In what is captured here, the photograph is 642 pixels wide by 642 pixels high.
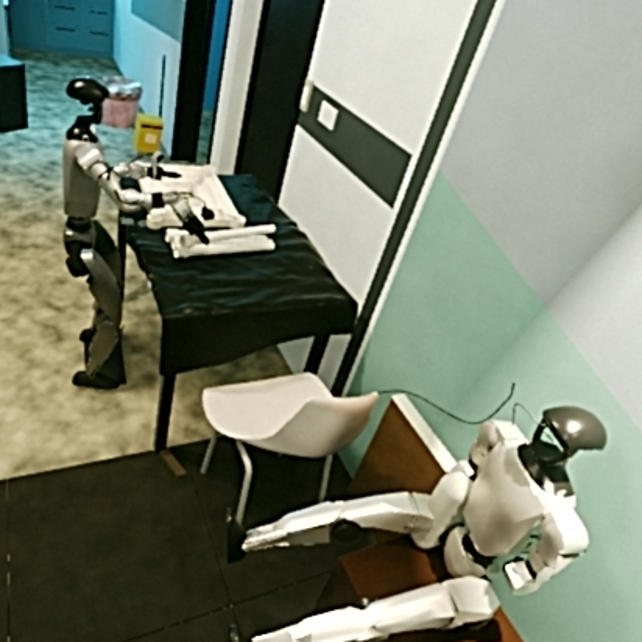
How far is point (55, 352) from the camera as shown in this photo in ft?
7.707

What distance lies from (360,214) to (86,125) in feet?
3.451

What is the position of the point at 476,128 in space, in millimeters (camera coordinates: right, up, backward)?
(438, 556, -1506)

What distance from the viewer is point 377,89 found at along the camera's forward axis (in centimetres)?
185.7

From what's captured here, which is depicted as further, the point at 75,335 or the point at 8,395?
the point at 75,335

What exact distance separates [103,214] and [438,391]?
2.653 m

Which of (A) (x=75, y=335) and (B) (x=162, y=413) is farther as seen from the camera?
(A) (x=75, y=335)

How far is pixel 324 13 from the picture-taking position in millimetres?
2093

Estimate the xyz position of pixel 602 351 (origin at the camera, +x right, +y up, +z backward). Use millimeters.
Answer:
(639, -64, -1282)

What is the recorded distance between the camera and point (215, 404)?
1.785 m

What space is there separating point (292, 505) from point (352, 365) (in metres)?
0.599

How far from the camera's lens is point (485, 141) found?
1.484 m

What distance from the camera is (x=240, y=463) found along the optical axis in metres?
2.167

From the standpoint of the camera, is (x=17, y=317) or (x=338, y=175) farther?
(x=17, y=317)

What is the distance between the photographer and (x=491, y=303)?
1.538 meters

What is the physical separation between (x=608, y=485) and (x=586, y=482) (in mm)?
54

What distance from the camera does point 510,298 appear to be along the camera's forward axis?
1.481 metres
